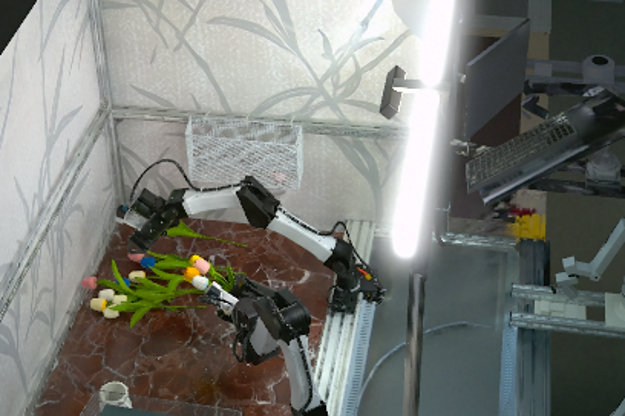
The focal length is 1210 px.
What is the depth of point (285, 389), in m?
3.198
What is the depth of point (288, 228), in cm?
338.5
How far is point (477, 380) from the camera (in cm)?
320.8
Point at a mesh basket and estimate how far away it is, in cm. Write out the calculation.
Pixel: (190, 159)
Endpoints: (186, 150), (303, 154)
Size in pixels = sqrt((303 - 186)**2 + (154 - 150)**2) = 117 px
Physical size ~ 36.1 cm
Distance from the camera = focal length * physical size / size in pixels = 1210 * 36.1 / 117 = 373.3 cm
